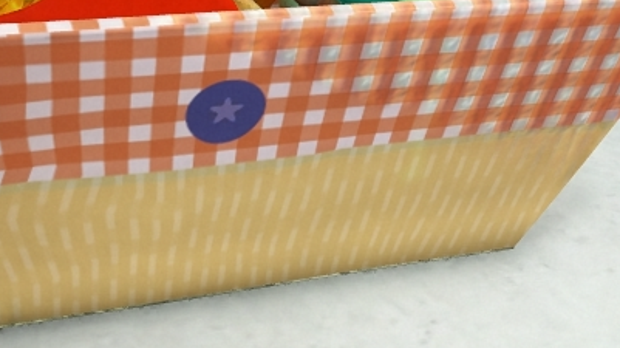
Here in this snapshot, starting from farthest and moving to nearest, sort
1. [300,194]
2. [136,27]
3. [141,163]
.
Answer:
[300,194], [141,163], [136,27]

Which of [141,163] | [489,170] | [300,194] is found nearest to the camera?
[141,163]

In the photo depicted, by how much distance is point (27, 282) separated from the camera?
233mm

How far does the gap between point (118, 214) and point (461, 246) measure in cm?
11.8

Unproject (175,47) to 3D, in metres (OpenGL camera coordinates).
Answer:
(-0.030, 0.028, -0.193)

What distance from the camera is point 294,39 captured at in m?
0.20

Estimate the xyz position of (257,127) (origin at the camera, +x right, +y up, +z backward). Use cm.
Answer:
(-1.3, 1.2, -21.9)

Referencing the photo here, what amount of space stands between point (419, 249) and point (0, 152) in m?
0.14

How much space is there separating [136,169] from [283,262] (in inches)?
2.55

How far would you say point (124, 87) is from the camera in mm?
197

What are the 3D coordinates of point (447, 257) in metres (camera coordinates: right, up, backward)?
(0.045, -0.027, -0.290)

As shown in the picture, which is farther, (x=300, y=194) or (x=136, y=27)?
(x=300, y=194)

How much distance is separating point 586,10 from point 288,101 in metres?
0.08

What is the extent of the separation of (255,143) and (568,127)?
97mm

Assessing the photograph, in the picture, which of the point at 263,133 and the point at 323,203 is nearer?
the point at 263,133

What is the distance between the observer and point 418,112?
23.5cm

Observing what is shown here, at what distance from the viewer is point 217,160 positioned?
0.731 feet

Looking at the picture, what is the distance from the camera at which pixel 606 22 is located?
0.23 metres

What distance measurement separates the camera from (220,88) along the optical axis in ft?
0.68

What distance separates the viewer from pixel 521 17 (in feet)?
0.73

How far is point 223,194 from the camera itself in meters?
0.23

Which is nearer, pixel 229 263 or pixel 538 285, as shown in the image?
pixel 229 263

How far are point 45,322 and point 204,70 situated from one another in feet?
0.31
